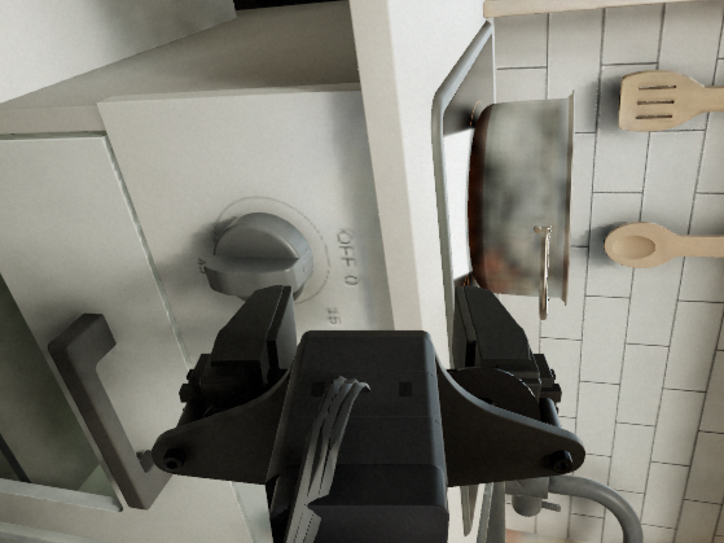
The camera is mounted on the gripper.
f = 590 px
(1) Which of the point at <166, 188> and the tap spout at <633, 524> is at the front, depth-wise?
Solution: the point at <166, 188>
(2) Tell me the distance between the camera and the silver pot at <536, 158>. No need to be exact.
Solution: 29 centimeters
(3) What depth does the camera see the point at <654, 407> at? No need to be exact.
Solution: 55 centimeters
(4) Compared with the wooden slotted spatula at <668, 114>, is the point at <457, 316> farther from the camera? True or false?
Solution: false
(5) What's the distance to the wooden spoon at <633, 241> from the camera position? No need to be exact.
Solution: 45 centimeters
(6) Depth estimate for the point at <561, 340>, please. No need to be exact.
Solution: 54 centimeters
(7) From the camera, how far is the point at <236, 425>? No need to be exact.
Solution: 14 centimeters
